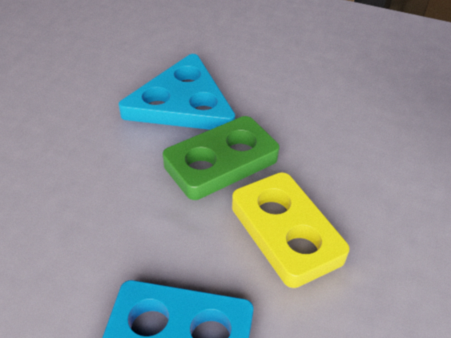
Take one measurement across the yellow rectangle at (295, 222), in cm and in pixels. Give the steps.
True size: about 2.7 cm
Endpoints: (259, 248), (317, 208)
Size in pixels = sqrt((317 - 259)^2 + (248 - 208)^2) = 70 px
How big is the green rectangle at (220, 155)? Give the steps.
True size: about 4.5 cm
Endpoints: (172, 178), (268, 134)
Size in pixels = sqrt((268 - 172)^2 + (178 - 134)^2) = 106 px
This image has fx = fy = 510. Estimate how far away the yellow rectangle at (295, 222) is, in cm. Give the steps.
Depth = focal length * true size / size in pixels = 510 * 2.7 / 70 = 19.7 cm
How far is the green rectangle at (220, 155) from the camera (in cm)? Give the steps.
Depth = focal length * true size / size in pixels = 510 * 4.5 / 106 = 21.7 cm
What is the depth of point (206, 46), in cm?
27.3
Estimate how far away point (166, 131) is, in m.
0.228
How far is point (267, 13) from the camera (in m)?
0.297
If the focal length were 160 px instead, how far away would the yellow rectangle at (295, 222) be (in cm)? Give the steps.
Depth = focal length * true size / size in pixels = 160 * 2.7 / 70 = 6.2 cm
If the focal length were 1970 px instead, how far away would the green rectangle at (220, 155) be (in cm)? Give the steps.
Depth = focal length * true size / size in pixels = 1970 * 4.5 / 106 = 83.6 cm
